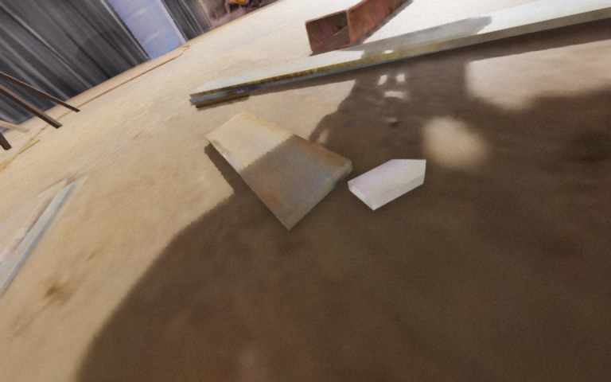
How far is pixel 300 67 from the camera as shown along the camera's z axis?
240mm

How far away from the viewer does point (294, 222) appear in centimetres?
10.0

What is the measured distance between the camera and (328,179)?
0.340 feet

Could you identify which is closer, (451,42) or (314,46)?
(451,42)

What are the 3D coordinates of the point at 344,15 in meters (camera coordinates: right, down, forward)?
(0.070, -0.312, 0.342)

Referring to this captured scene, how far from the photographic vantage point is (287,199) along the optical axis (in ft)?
0.339

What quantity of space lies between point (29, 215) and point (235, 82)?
11.22 inches

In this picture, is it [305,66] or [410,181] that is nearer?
[410,181]

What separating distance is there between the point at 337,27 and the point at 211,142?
32.2 cm

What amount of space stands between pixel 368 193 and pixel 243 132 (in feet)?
0.436

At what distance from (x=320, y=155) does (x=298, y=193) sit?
0.102 ft

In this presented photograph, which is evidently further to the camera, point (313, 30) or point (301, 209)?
point (313, 30)

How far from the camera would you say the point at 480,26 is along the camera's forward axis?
0.158 m

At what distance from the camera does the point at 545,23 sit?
13.4cm

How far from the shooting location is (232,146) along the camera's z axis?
0.164 metres

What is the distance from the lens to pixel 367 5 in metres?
0.269

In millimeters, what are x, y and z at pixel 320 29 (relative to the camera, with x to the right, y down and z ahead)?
(24, -264, 314)

